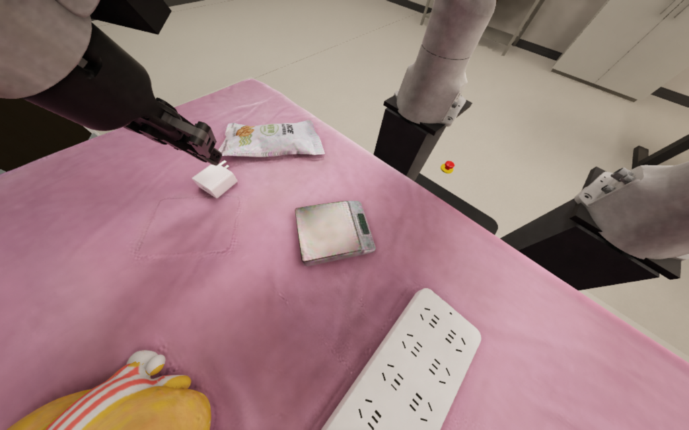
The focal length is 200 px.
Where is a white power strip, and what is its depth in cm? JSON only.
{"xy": [410, 381], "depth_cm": 23.2}
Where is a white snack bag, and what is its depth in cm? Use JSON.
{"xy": [298, 140], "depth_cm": 42.6}
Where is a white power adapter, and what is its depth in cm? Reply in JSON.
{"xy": [218, 175], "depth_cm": 36.3}
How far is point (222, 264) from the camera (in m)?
0.312
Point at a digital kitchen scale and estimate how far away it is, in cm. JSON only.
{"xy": [324, 228], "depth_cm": 33.4}
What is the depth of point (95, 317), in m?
0.266
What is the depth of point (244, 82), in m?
0.570
